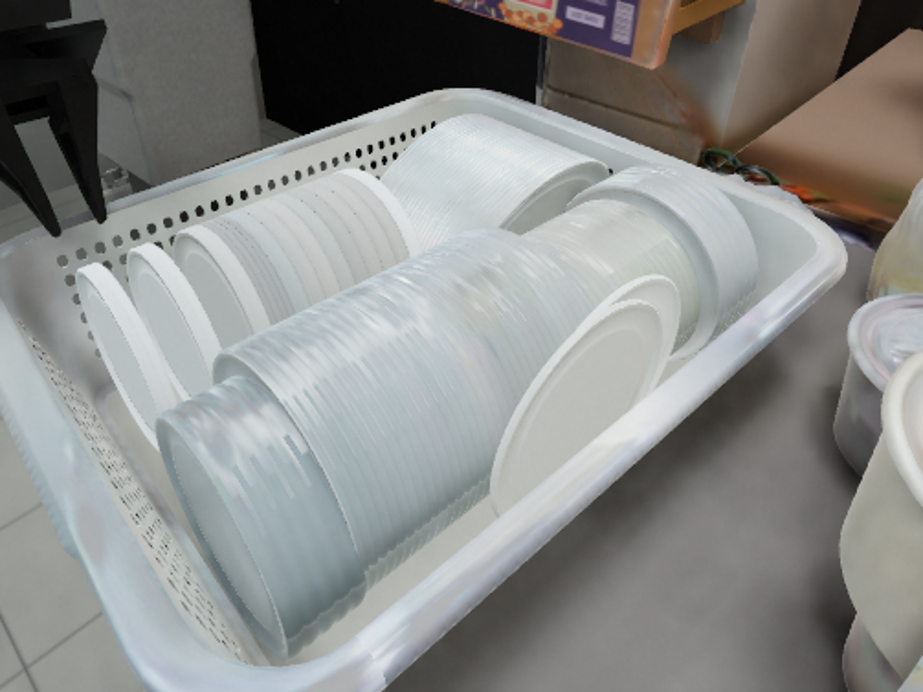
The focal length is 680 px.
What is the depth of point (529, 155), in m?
0.457
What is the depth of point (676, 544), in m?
0.371
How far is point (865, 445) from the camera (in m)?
0.393
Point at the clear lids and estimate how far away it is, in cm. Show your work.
Position in the image: (232, 502)
Edge pixels: (202, 392), (322, 633)
Apparent size = √((322 − 202)² + (633 − 392)²) = 269 px
Real size ≈ 11.2 cm
Distance = focal length × real size ÷ apparent size = 680 × 11.2 ÷ 269 = 28.3 cm
